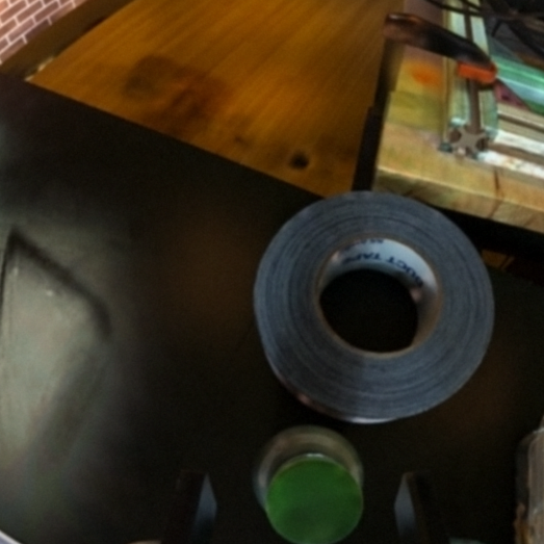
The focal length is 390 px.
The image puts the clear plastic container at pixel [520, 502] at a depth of 8.0 in.
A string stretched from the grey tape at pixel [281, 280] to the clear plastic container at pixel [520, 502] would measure 9.0 in.
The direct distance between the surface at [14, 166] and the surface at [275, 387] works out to 14.0 in.
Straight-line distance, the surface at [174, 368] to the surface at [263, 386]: 2.5 in.
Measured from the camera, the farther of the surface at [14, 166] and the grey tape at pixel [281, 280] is the surface at [14, 166].
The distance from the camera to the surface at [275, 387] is 10.4 in.
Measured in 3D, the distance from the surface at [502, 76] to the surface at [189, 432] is 14.9 in.
